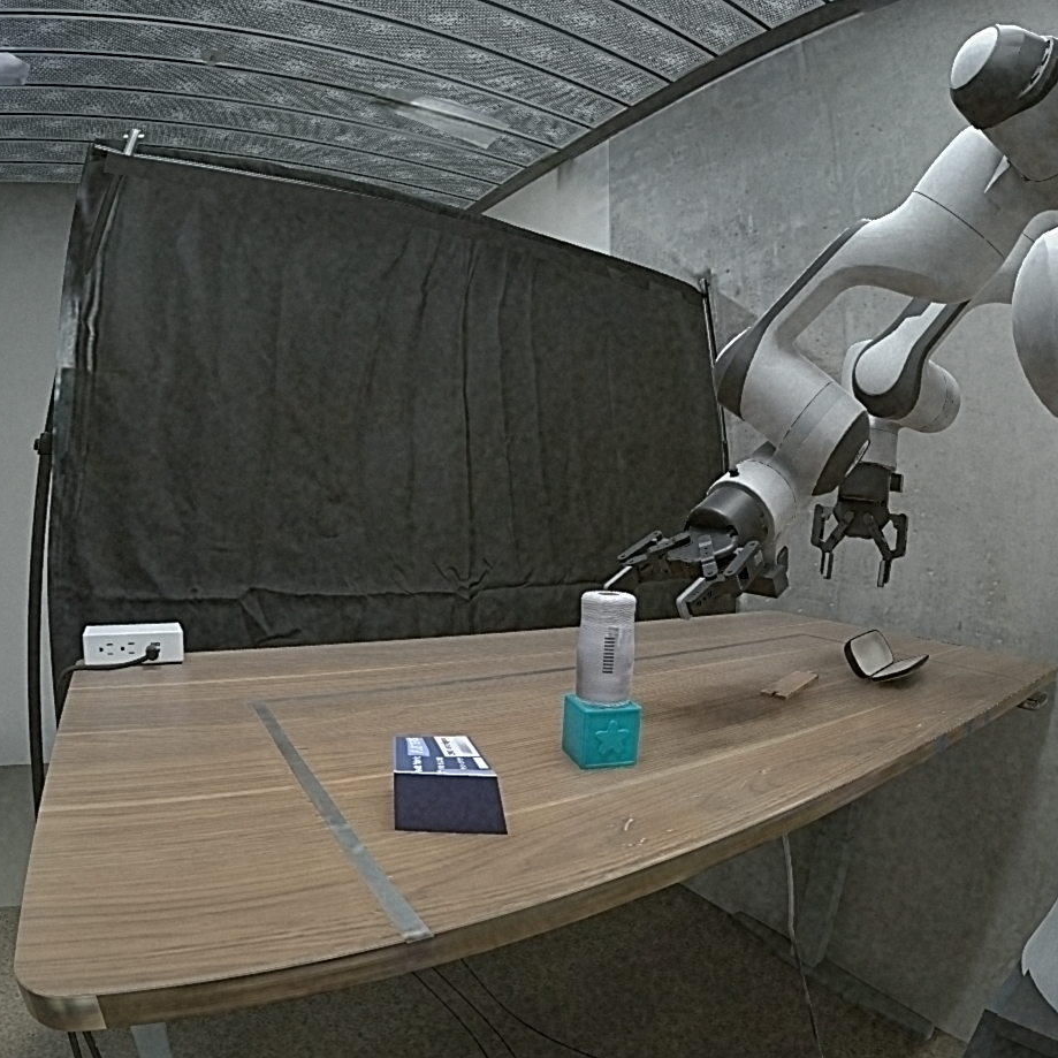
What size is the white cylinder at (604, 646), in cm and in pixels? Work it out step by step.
Physical size ≈ 9.9 cm
Edge pixels: (603, 706), (606, 591)
Size in pixels = √((606 − 603)² + (706 − 591)²) = 115 px
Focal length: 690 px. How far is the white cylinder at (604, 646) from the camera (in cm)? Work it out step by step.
Depth = focal length × physical size / size in pixels = 690 × 9.9 / 115 = 59.4 cm
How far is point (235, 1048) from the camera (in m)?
1.12
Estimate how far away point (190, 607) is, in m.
1.01
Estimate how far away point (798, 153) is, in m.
1.43
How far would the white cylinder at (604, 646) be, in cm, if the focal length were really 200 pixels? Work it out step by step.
Depth = focal length × physical size / size in pixels = 200 × 9.9 / 115 = 17.2 cm
